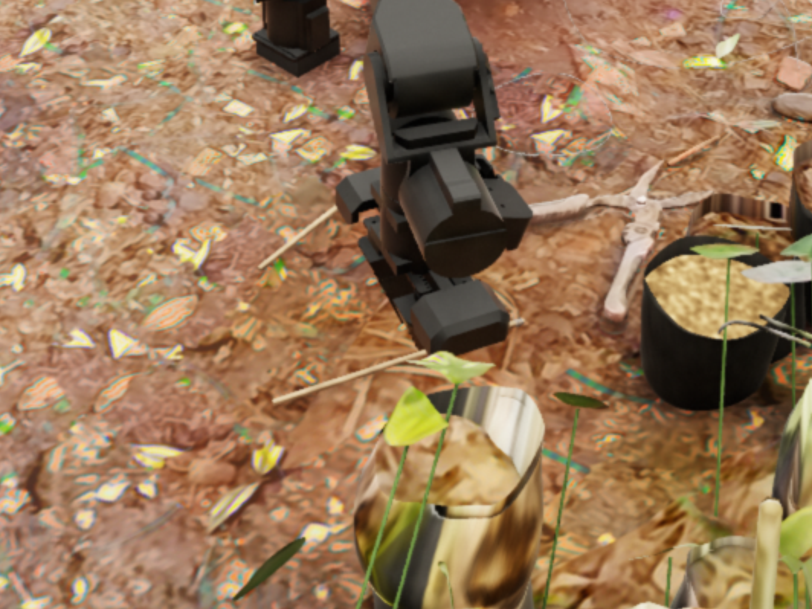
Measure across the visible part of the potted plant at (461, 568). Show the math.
Physical size ≈ 10.6 cm
Edge pixels: (355, 550), (530, 580)
Size in the image = √((530 - 355)² + (580 - 550)²) = 178 px
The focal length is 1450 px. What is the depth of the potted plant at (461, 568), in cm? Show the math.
Distance = focal length · physical size / size in the image = 1450 · 10.6 / 178 = 86.3 cm
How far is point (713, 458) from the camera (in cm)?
101.6
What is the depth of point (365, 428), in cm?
109.4
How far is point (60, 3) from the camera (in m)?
1.553
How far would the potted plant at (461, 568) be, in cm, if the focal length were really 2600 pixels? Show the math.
Distance = focal length · physical size / size in the image = 2600 · 10.6 / 178 = 154.8 cm
